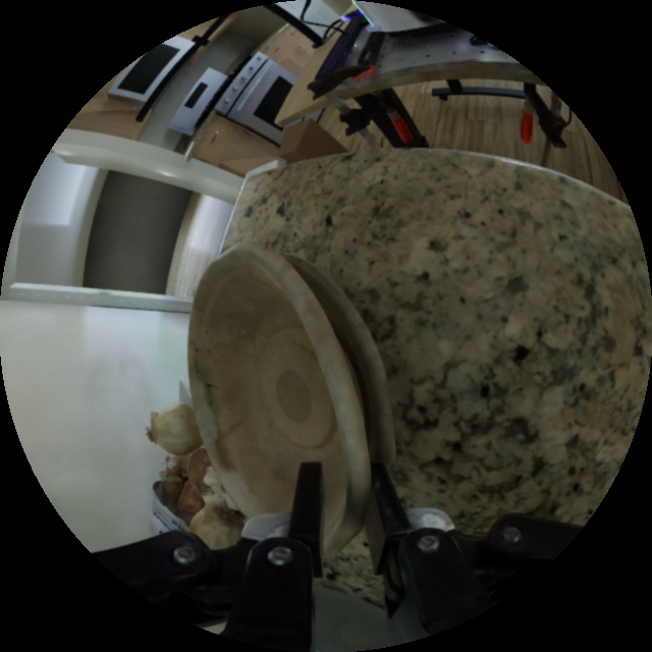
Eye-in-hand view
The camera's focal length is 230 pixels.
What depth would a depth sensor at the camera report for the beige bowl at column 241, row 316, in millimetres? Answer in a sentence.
In camera coordinates, the beige bowl at column 241, row 316 has a depth of 180mm.

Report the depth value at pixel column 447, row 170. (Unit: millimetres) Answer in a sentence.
Pixel column 447, row 170 is at a depth of 111mm.

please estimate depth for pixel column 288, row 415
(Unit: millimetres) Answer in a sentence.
The camera sees pixel column 288, row 415 at a depth of 170mm.

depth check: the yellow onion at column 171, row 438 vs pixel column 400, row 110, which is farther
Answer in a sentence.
Of the yellow onion at column 171, row 438 and pixel column 400, row 110, the more distant from the viewpoint is pixel column 400, row 110.

